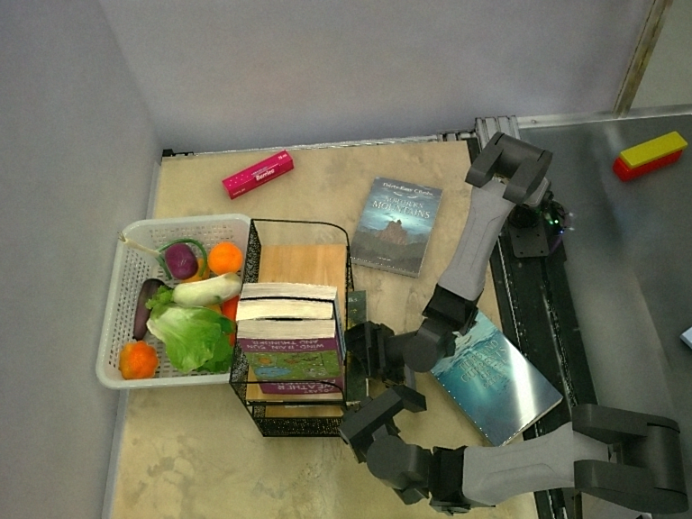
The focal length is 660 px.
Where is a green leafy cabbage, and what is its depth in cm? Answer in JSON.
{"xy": [186, 347], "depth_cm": 114.5}
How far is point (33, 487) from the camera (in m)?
0.91
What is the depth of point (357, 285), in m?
1.31
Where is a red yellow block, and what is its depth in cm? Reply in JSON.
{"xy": [619, 166], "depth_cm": 138.7}
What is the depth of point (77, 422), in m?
1.06
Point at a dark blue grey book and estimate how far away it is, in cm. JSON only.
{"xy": [409, 212], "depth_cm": 137.4}
